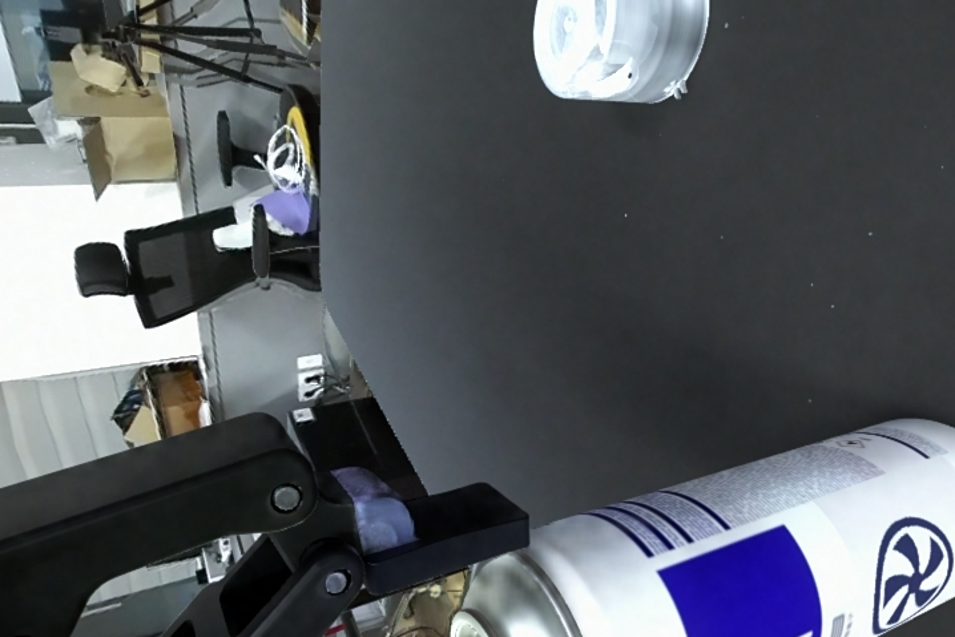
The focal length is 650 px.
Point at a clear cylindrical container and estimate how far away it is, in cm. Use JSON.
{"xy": [635, 4], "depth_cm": 25.8}
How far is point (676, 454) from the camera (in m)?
0.340
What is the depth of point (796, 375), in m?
0.269
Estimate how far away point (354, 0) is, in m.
0.619
